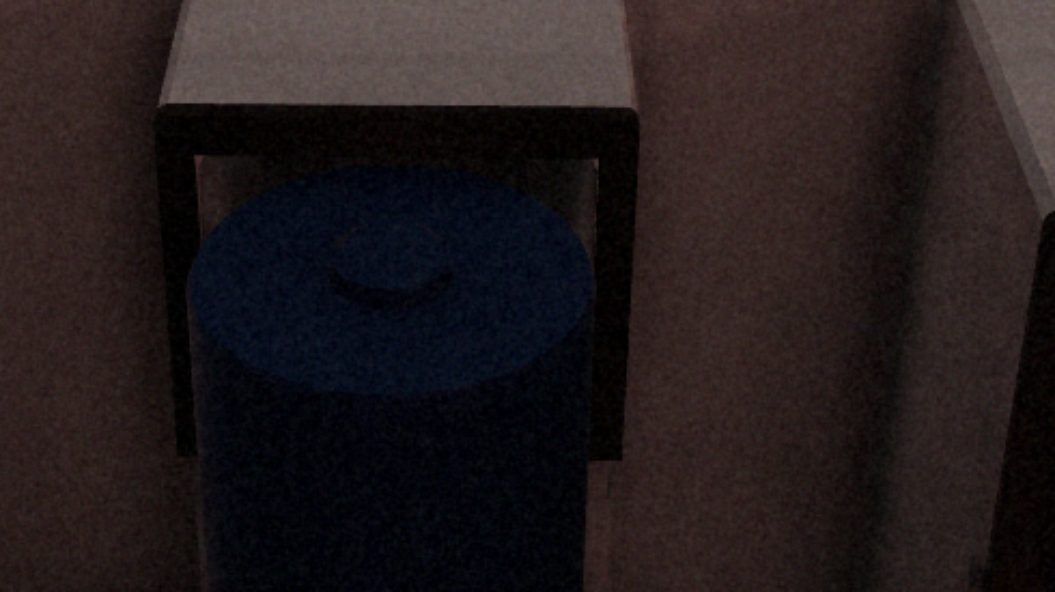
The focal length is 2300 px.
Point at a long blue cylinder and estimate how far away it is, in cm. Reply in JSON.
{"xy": [412, 362], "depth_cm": 7.8}
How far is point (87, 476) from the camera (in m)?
0.112
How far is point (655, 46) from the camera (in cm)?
10.0
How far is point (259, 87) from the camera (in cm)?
8.8
